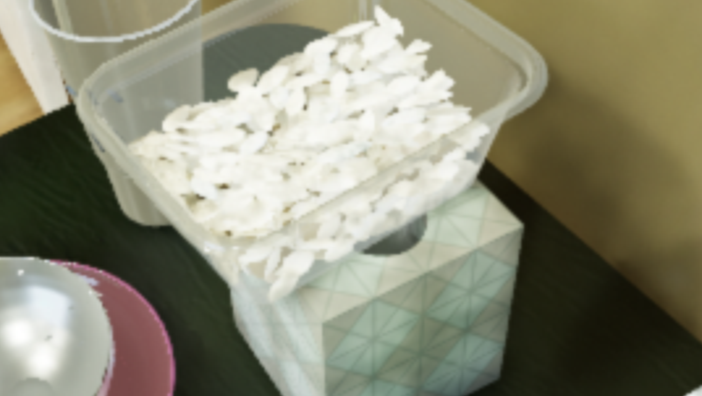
Between the bowl at (43,329) and the tissue box at (407,308), how far is it in meters?

Roughly 0.226 meters in a straight line.

How much more depth does the point at (45,79) have than the clear plastic box at (276,11) in meters?

I'd say 1.133 meters.

Estimate how far from the lens the point at (551,263) is. Use meters.

The point at (551,263) sits about 0.667 meters away.

I want to know how far the bowl at (43,329) is from the camera. Use meters.

Around 0.602 meters.

